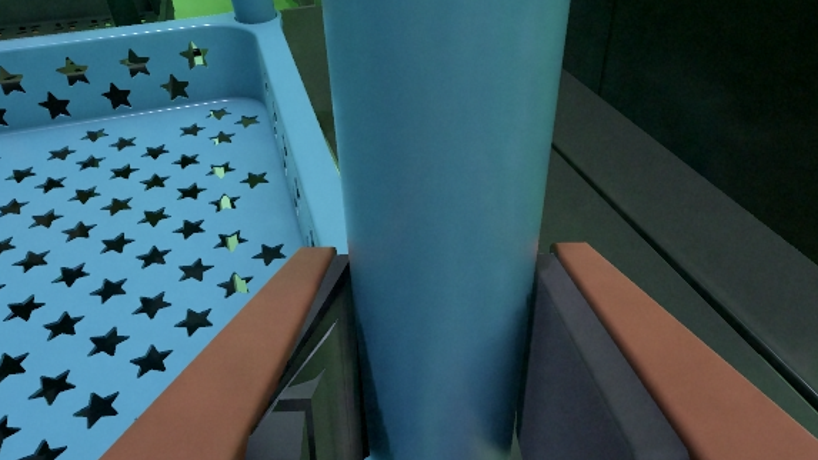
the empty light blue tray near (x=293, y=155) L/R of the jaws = left
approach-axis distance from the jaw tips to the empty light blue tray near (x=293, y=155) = 4.6 inches
